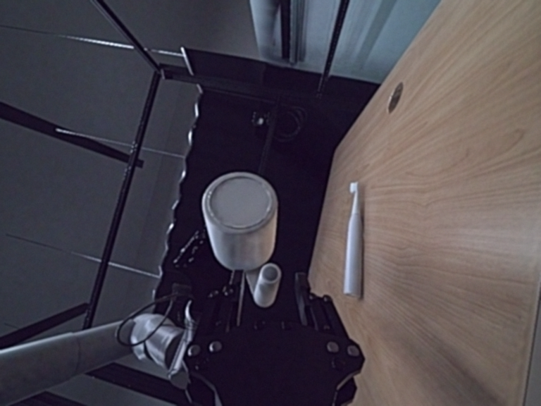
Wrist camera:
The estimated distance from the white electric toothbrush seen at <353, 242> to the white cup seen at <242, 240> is 25.3 centimeters.
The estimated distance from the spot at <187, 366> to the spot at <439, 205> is 23.6 centimeters.
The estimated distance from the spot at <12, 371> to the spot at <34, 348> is 4.0 centimeters.
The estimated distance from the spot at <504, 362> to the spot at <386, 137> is 33.1 centimeters.
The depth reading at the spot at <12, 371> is 35.8 centimeters.
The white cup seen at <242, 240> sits 17.7 centimeters from the camera.
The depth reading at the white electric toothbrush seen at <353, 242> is 36.4 centimeters.
